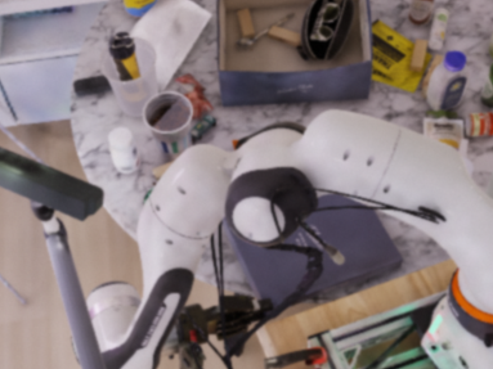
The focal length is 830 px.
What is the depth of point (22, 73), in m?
2.414
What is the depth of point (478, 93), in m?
1.693
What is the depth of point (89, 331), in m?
1.004
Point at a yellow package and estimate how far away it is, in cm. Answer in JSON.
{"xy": [384, 41], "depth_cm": 177.5}
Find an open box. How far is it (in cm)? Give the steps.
Position in the image: (246, 67)
Endpoints: (217, 38), (371, 30)
Size in pixels = √((371 − 217)² + (38 − 30)²) = 154 px
Actual size ≈ 32.2 cm
Distance = focal length × actual size ÷ size in pixels = 830 × 32.2 ÷ 154 = 173.5 cm
